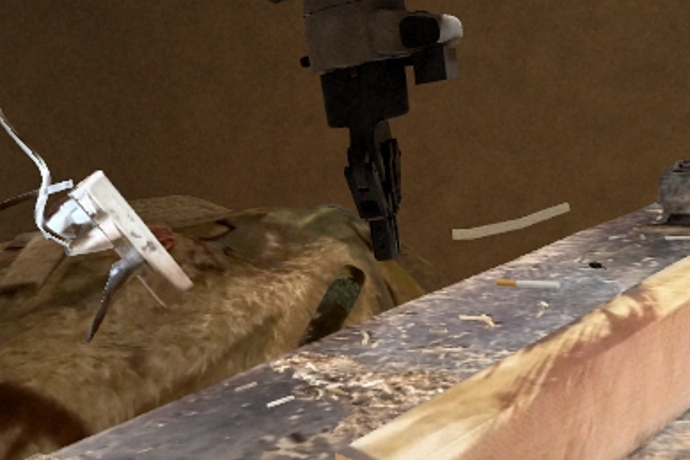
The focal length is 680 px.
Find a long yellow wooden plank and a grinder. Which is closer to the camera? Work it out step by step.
Long yellow wooden plank: pixel (543, 428), depth ≈ 35.6 cm
Grinder: pixel (680, 194), depth ≈ 79.2 cm
Compare the depths: 35.6 < 79.2
Answer: long yellow wooden plank
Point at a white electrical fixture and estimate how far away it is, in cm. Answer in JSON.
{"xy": [66, 222], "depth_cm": 59.2}
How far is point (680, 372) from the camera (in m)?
0.434
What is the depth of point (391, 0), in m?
0.549
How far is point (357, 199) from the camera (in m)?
0.587
